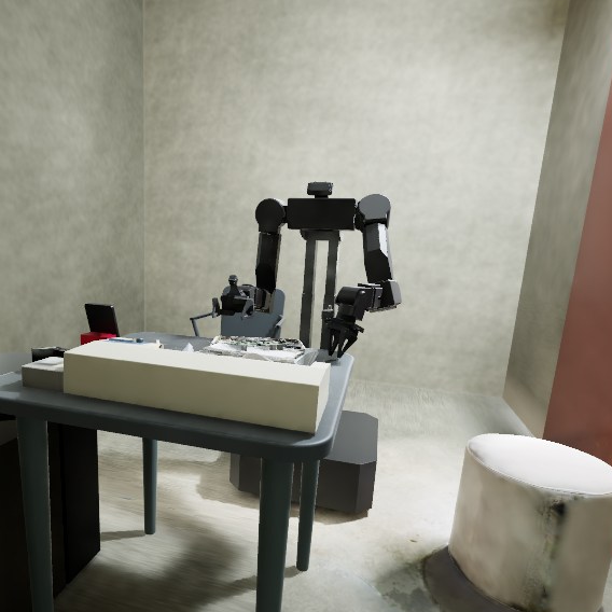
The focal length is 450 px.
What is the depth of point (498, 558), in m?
1.38
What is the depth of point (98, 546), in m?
1.55
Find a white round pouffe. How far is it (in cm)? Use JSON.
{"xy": [547, 524], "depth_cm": 128.5}
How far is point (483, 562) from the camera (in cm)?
141.8
